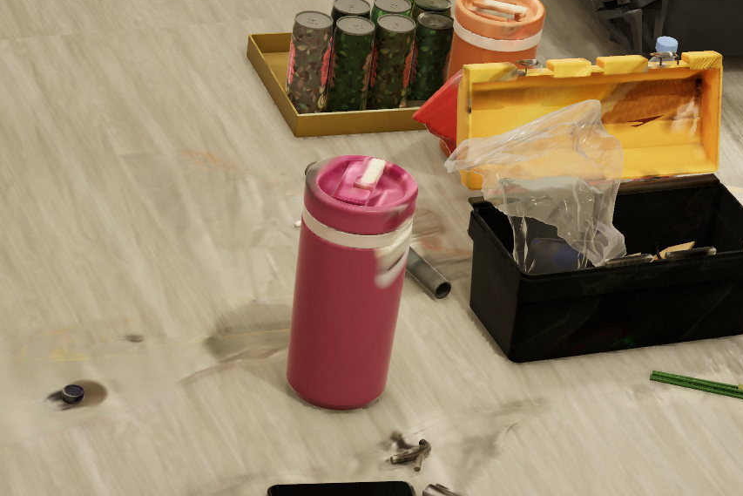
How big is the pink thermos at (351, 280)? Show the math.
Actual size ≈ 30.9 cm
Edges: (338, 410), (364, 156)
Size in the image = √((364 − 338)² + (410 − 156)²) = 255 px
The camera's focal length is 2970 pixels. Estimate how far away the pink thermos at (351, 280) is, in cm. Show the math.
Depth = focal length × actual size / size in the image = 2970 × 30.9 / 255 = 359.9 cm
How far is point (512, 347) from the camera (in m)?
3.702
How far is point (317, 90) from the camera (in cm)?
417.3
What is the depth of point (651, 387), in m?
3.714
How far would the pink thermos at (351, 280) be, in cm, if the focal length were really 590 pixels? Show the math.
Depth = focal length × actual size / size in the image = 590 × 30.9 / 255 = 71.5 cm
